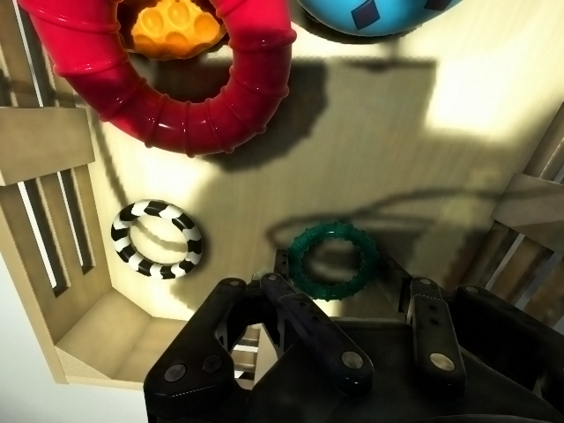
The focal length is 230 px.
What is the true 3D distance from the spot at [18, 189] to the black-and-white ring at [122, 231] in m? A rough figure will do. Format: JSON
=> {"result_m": 0.05}
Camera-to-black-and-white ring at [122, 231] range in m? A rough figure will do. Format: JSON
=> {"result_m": 0.15}
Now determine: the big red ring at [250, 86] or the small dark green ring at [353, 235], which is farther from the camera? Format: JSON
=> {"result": "small dark green ring"}
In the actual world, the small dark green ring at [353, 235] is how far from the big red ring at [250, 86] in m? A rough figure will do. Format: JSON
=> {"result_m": 0.10}
